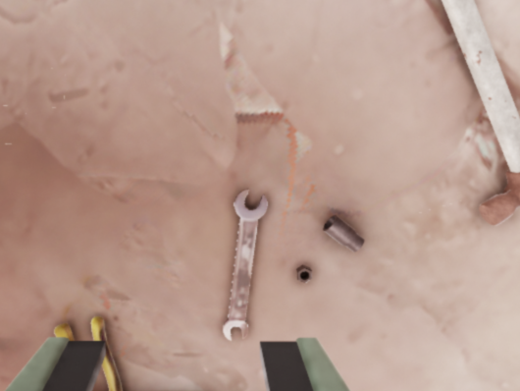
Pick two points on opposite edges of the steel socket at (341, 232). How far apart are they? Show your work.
True size ≈ 4.1 cm
Edges: (327, 221), (360, 247)
Size in pixels = √((360 - 327)² + (247 - 221)²) = 42 px
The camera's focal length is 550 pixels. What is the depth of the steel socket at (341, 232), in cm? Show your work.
Depth = focal length × true size / size in pixels = 550 × 4.1 / 42 = 53.7 cm
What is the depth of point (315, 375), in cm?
9.8
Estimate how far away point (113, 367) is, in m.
0.583
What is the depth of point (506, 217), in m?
0.536
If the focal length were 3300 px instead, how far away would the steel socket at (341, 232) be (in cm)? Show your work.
Depth = focal length × true size / size in pixels = 3300 × 4.1 / 42 = 322.1 cm
